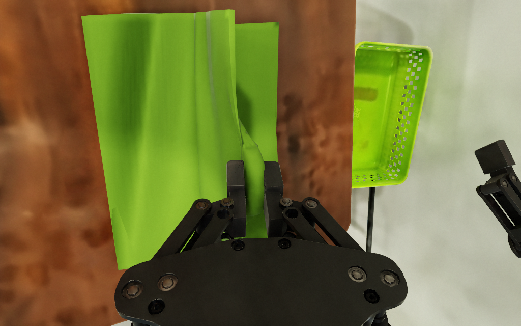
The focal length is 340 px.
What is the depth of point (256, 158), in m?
0.156
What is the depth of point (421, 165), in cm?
78.0
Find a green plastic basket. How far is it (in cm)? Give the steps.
Position in the image: (375, 109)
Edge pixels: (390, 185), (394, 43)
Size in pixels = √((394 - 390)² + (185 - 43)²) = 142 px
Physical size ≈ 27.2 cm
Depth = focal length × physical size / size in pixels = 340 × 27.2 / 142 = 65.1 cm
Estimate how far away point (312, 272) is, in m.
0.110
